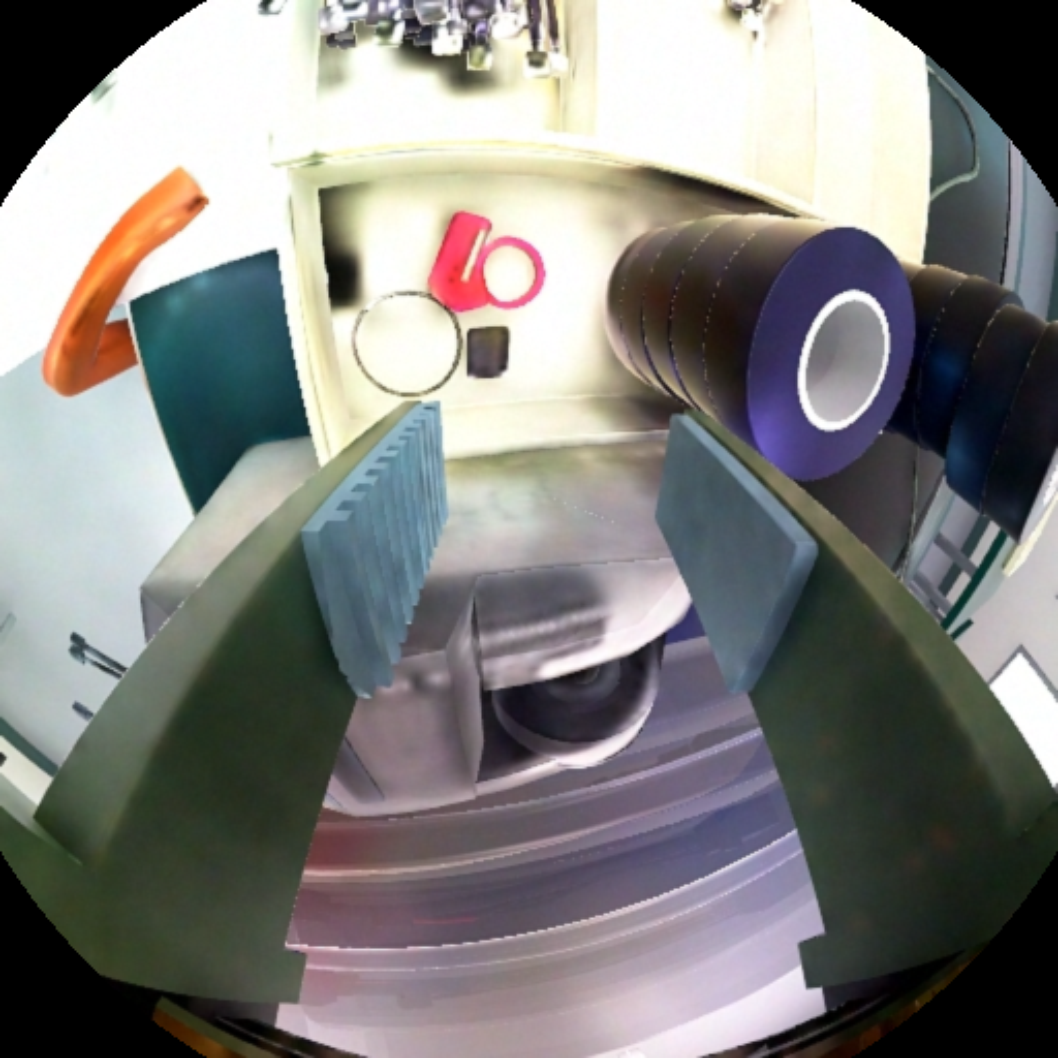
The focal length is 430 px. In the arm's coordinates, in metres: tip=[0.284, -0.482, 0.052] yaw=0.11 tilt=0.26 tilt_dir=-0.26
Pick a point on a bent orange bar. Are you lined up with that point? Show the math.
Bent orange bar: at (87, 346)
Going straight down, the gripper lands at: (482, 350)
Error right in the image ≈ -0.164 m
Error up in the image ≈ 0.038 m
Image right, in the arm's axes = (cos(yaw), sin(yaw)) = (cos(0.11), sin(0.11)) = (0.994, 0.110)
Image up, in the arm's axes = (-sin(yaw), cos(yaw)) = (-0.110, 0.994)
Move = error right * image right + error up * image up = -0.164 * (0.994, 0.110) + 0.038 * (-0.110, 0.994) = (-0.167, 0.020) m
Goal = tip + move = (0.284, -0.482) + (-0.167, 0.020) = (0.117, -0.462) m
Length of the move = sqrt((-0.167)^2 + 0.020^2) = 0.168 m
Lined up (within 0.02 m)? 0.168 >= 0.02, so no
